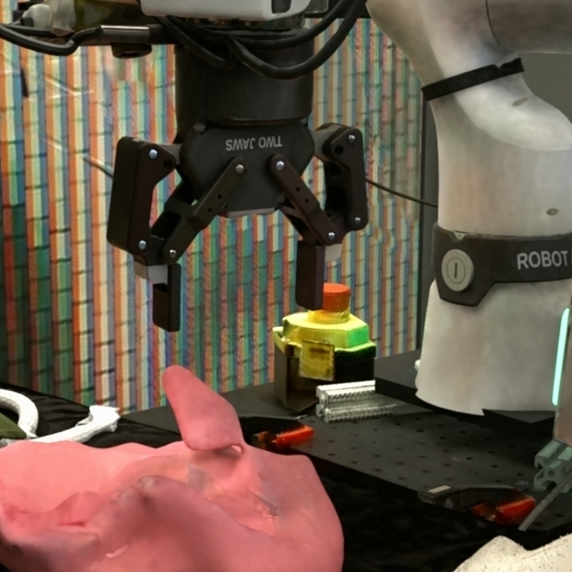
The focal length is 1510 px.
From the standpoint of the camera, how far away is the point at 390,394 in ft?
4.123

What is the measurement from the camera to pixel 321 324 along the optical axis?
53.14 inches

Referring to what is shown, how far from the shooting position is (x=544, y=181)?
1157mm

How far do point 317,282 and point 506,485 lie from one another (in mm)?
329

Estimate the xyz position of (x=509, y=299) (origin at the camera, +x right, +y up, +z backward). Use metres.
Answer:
(0.174, -0.011, -1.171)

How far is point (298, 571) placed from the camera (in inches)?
30.84

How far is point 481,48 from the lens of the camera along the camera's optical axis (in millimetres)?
1166

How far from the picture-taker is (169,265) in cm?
80.1

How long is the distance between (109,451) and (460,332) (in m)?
0.355

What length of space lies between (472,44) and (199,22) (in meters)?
0.425

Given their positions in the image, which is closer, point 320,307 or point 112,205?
point 112,205

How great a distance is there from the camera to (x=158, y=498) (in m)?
0.802

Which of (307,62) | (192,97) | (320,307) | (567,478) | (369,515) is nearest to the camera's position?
(307,62)

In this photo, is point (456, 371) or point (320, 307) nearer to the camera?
point (320, 307)

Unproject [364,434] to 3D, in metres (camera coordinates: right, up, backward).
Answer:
(0.065, -0.122, -1.244)

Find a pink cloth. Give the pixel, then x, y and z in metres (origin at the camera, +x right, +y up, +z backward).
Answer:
(198,517), at (-0.046, -0.121, -0.793)

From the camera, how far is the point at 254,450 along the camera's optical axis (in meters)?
0.885

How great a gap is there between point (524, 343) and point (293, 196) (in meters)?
0.404
